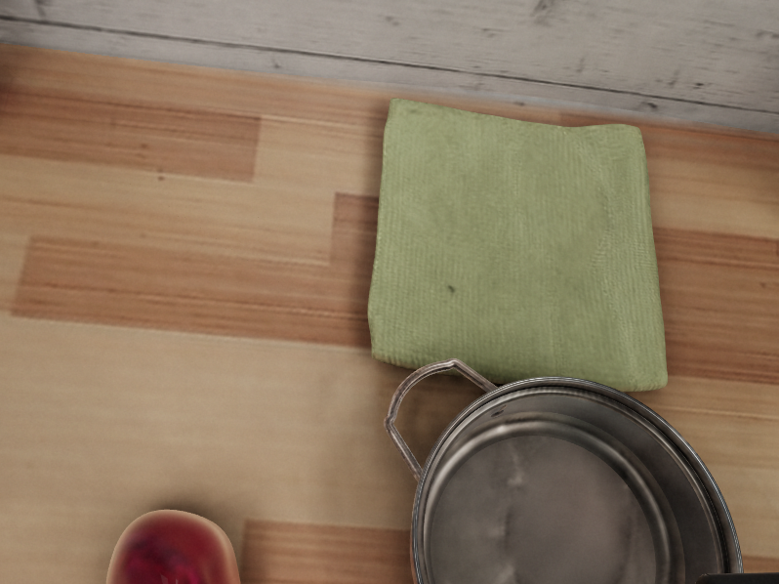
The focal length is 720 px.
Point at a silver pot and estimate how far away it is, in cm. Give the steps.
Position in the image: (585, 482)
Edge pixels: (415, 491), (720, 491)
Apparent span = 720 - 415 = 305 px
Actual span ≈ 9.3 cm
Depth = focal length * actual span / apparent span = 720 * 9.3 / 305 = 22.0 cm
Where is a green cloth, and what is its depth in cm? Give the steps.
Position in the image: (526, 217)
Edge pixels: (376, 234), (656, 260)
Apparent span = sqrt((656 - 376)^2 + (260 - 234)^2) = 281 px
Actual span ≈ 10.4 cm
Depth = focal length * actual span / apparent span = 720 * 10.4 / 281 = 26.6 cm
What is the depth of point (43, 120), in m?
0.269
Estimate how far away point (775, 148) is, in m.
0.303
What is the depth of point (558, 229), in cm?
26.8
